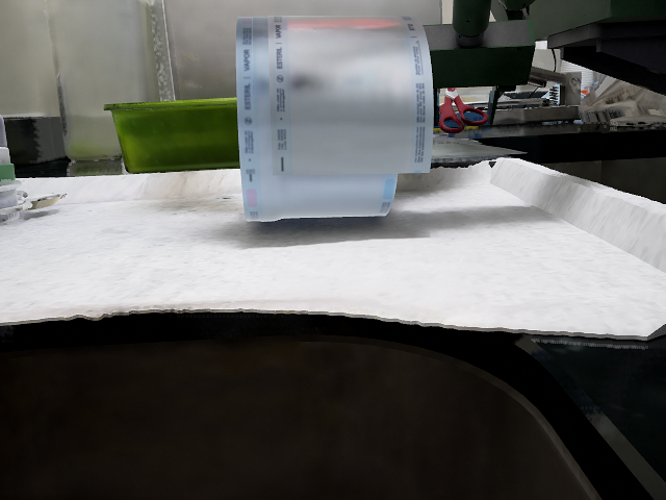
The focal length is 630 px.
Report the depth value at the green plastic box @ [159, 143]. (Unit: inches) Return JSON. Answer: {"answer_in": 25.5}
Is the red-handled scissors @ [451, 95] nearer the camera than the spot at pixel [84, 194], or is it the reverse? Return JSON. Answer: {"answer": "spot at pixel [84, 194]"}
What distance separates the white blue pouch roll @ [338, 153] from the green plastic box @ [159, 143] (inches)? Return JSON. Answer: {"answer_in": 13.2}
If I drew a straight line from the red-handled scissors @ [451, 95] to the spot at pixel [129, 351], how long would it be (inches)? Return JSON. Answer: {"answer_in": 30.5}
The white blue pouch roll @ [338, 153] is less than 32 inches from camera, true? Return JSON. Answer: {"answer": true}
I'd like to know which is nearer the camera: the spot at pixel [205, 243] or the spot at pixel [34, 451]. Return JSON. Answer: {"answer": "spot at pixel [34, 451]"}
